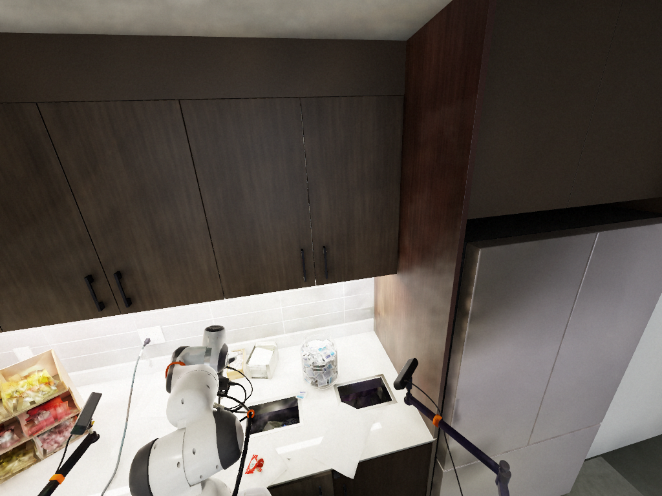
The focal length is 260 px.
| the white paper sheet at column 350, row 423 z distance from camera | 4.0 ft |
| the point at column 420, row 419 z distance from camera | 4.0 ft |
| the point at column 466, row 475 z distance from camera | 4.0 ft |
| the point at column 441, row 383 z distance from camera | 3.3 ft |
